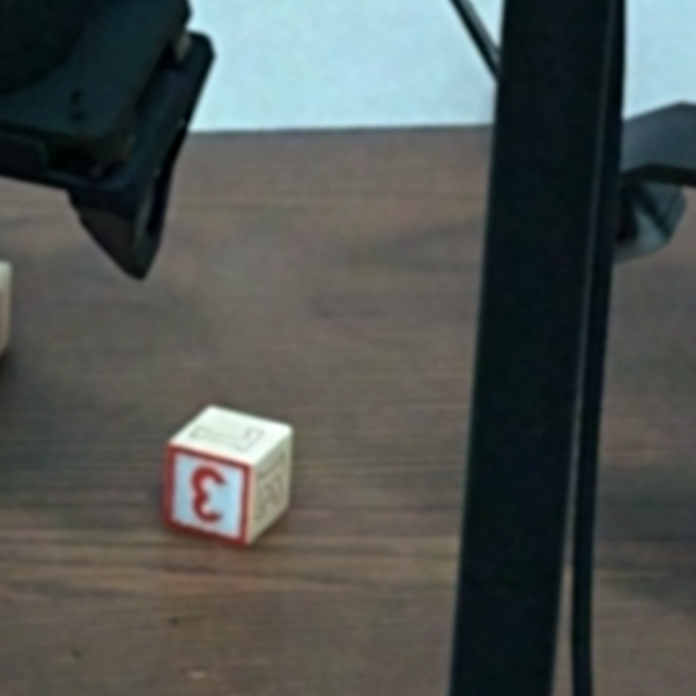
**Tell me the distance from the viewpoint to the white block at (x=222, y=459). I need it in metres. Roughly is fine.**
Looking through the camera, the white block at (x=222, y=459) is about 1.9 m away.

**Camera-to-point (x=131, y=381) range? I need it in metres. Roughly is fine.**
From the lens, point (x=131, y=381) is about 2.0 m away.

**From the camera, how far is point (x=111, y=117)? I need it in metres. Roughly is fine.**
Point (x=111, y=117) lies at roughly 1.8 m from the camera.

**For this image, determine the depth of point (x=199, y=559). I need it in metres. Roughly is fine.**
The distance between the lens and point (x=199, y=559) is 1.9 m.

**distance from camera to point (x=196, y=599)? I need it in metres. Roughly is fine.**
From the lens, point (x=196, y=599) is about 1.9 m away.

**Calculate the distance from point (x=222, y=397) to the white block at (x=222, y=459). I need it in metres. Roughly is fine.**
The Euclidean distance from point (x=222, y=397) to the white block at (x=222, y=459) measures 0.1 m.

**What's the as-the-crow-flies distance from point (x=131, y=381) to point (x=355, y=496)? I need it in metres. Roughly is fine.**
Point (x=131, y=381) and point (x=355, y=496) sit about 0.1 m from each other.

